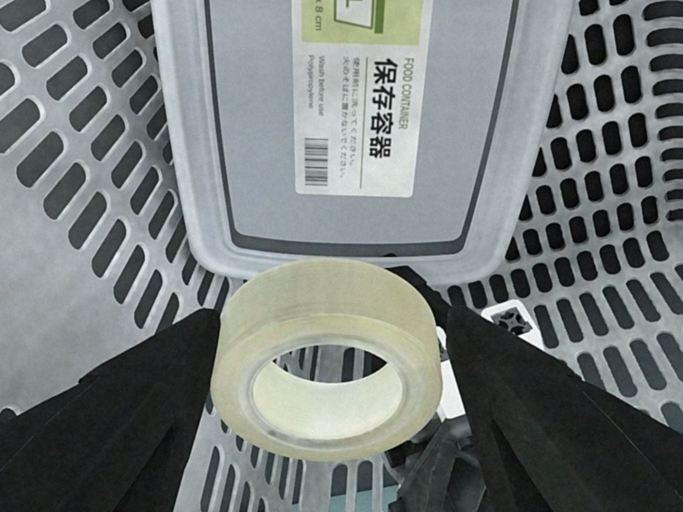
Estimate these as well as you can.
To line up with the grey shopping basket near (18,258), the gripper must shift left.
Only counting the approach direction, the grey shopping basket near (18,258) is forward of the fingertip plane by 0.09 meters.
